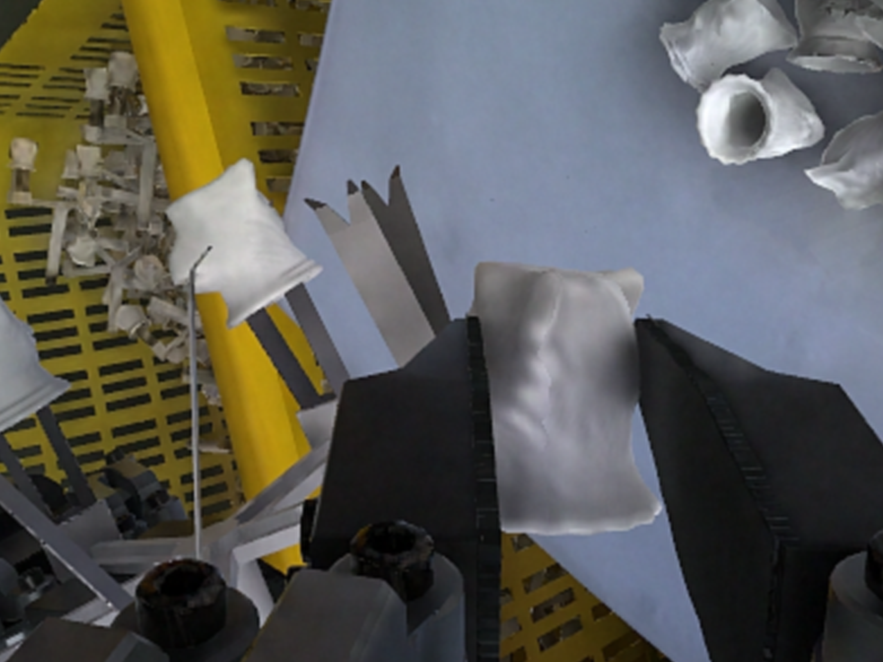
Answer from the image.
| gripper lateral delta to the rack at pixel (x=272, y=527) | left 4.4 cm |
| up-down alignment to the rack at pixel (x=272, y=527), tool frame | down 5.6 cm |
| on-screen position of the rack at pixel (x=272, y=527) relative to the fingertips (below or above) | below |
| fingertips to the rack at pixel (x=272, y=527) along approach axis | 4.3 cm |
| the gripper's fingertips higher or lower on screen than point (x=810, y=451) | higher |
